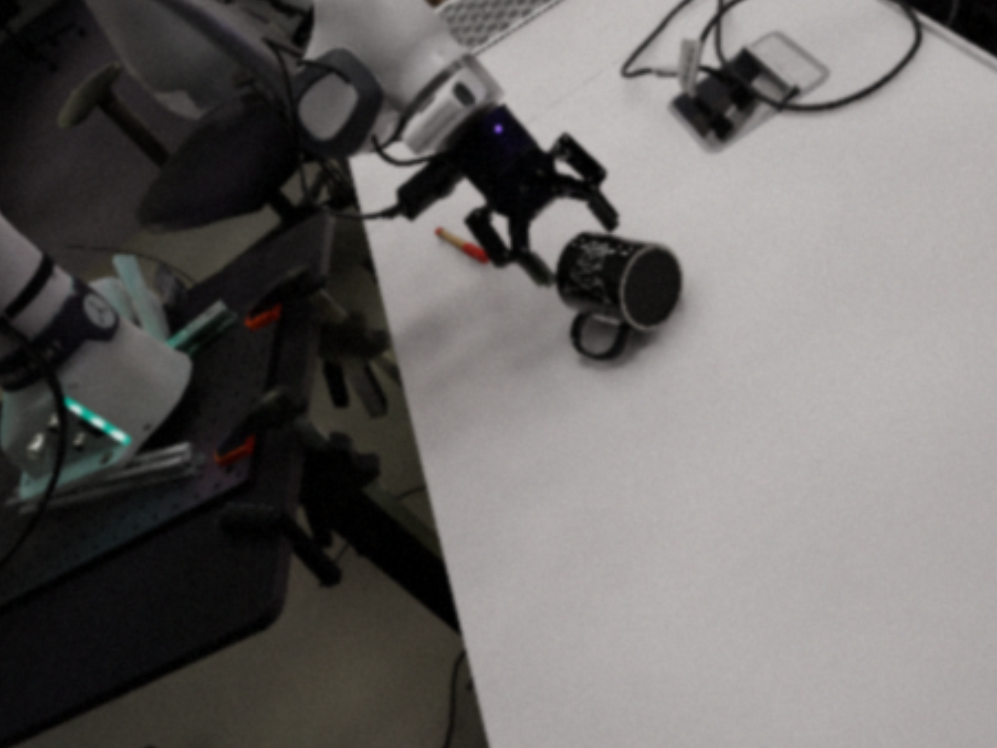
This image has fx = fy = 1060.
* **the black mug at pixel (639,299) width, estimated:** 116 millimeters
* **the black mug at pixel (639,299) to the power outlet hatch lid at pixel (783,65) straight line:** 396 millimeters
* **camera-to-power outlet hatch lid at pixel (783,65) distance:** 1202 millimeters
